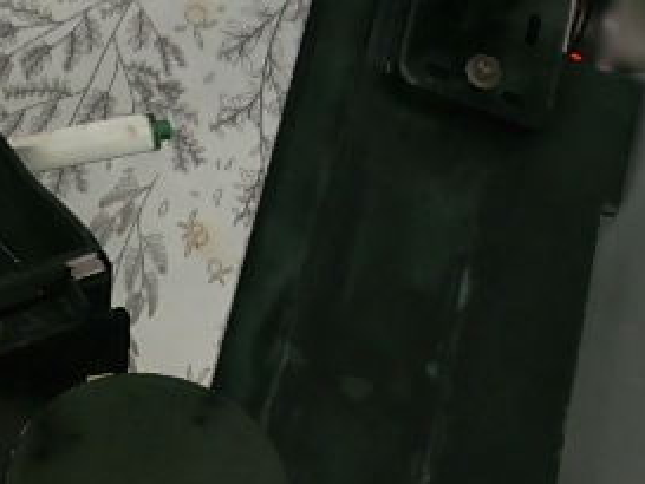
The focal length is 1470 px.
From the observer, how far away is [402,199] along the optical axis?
2.009 feet

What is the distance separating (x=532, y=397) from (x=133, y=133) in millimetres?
217

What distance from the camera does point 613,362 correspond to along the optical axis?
0.62 meters

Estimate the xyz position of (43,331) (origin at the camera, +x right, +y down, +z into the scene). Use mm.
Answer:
(-72, 23, 380)

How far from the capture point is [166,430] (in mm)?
300

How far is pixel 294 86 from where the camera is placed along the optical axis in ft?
2.05

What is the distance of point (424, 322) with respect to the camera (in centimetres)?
59.8

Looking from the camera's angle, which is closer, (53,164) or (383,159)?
(53,164)

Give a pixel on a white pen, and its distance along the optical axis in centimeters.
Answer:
(107, 145), 47.3 centimeters

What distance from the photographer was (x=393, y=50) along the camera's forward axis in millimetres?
649

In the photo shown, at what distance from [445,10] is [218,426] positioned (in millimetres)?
366

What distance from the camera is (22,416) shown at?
0.37 metres

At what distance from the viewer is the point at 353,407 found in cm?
57.7

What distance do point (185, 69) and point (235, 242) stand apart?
0.07m

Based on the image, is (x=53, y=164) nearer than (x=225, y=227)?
Yes

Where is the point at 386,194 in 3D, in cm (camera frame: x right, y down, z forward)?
(2.6, -1.9, 61.1)

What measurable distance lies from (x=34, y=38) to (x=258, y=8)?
96 millimetres
